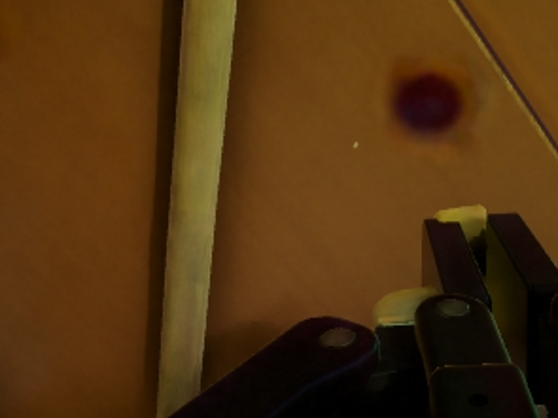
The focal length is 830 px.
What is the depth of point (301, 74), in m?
0.218
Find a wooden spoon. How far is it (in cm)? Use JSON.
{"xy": [174, 377], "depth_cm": 23.6}
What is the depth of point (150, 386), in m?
0.251
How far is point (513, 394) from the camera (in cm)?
9.4
